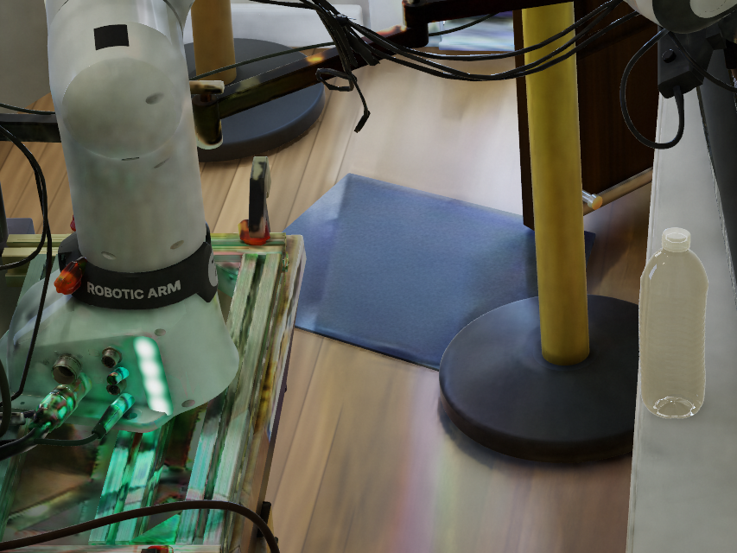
Find the true width of the empty clear plastic bottle near (x=661, y=314). Give it in m. About 0.06 m.
What's the as-the-crow-flies distance from the yellow post near (x=564, y=383) to the empty clear plastic bottle near (x=661, y=314) in m? About 1.09 m.
How far back from the lens is the empty clear plastic bottle near (x=661, y=314) in m? About 2.43 m.
